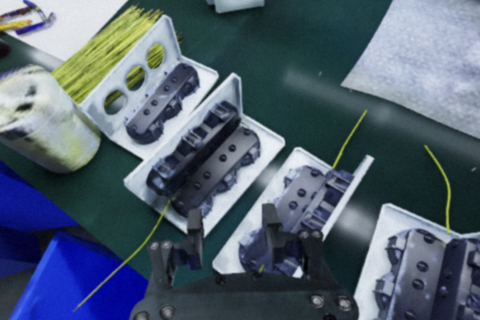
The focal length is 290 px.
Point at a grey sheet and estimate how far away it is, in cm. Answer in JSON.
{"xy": [478, 65], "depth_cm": 40.3}
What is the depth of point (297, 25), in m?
0.487
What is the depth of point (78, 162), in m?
0.413
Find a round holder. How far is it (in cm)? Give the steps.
Pixel: (44, 108)
Edge pixels: (4, 144), (64, 91)
Apparent span = √((64 - 4)² + (144 - 91)²) = 80 px
Actual span ≈ 9.2 cm
Depth = focal length · actual span / apparent span = 290 · 9.2 / 80 = 33.4 cm
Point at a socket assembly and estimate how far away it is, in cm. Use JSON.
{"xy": [174, 84], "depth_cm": 43.3}
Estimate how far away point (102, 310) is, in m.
0.738
